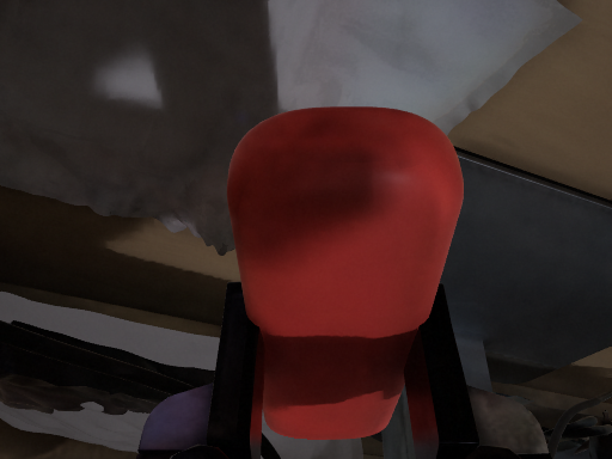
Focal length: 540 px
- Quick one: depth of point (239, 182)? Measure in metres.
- 0.076 meters
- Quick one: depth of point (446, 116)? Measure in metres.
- 0.189 meters
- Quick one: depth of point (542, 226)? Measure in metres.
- 0.250 meters
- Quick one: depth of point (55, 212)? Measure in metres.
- 0.252 meters
